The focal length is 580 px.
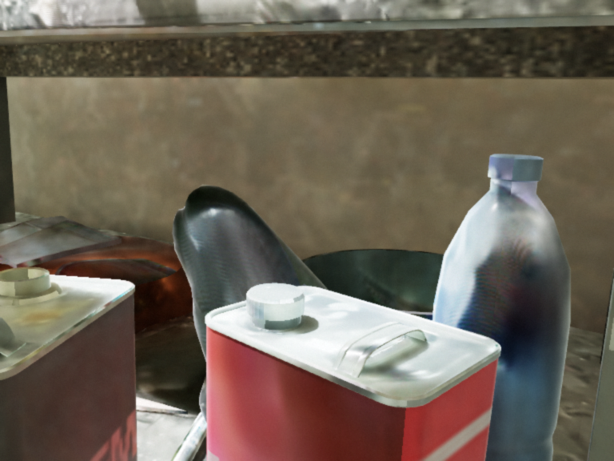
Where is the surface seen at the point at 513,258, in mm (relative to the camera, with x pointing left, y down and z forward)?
(-123, 17, 344)

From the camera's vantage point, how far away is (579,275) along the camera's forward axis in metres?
1.012

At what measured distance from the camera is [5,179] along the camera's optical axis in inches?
62.23

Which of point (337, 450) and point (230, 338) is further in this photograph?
point (230, 338)

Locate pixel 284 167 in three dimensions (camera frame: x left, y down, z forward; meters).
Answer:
(0.050, -0.138, 1.269)

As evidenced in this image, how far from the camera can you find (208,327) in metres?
0.355

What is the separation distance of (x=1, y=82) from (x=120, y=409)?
142.6cm

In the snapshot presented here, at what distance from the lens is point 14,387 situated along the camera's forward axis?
0.907 feet

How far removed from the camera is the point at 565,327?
357 mm

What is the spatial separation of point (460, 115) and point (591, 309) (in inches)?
16.28

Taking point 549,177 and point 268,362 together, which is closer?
point 268,362

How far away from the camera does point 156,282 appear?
851 mm

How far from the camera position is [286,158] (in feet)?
4.140

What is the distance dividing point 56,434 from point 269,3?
31.3cm

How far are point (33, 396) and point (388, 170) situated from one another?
0.934 metres

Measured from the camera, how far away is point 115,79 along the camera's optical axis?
1.470m

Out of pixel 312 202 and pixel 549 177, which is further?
pixel 312 202
